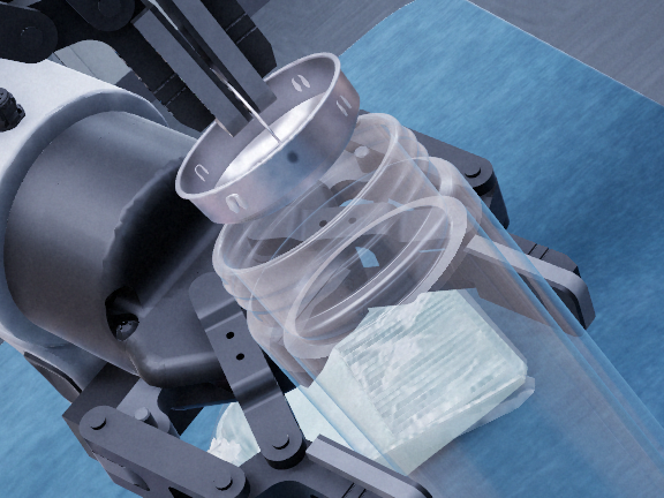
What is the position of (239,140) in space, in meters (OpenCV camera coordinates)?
(-0.024, -0.028, 0.468)

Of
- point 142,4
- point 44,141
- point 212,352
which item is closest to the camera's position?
point 142,4

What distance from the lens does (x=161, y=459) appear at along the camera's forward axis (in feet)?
1.66

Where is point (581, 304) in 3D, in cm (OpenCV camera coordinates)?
(7.0, 1.6, 51.1)

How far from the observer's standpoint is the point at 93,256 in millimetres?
540

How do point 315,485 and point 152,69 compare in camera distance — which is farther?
point 315,485

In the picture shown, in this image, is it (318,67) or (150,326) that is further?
(150,326)

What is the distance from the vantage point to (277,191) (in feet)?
1.40

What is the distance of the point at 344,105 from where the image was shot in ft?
1.42

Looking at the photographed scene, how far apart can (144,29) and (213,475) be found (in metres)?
0.14

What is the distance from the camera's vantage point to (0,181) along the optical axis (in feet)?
1.83

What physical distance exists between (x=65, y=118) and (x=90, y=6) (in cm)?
16.0

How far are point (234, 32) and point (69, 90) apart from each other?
0.16m

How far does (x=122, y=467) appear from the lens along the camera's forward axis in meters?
0.52

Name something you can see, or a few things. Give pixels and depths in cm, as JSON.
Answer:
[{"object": "silver disc", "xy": [257, 171], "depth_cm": 42.3}]

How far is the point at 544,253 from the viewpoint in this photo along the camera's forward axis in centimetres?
52.2

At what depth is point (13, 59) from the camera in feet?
1.35
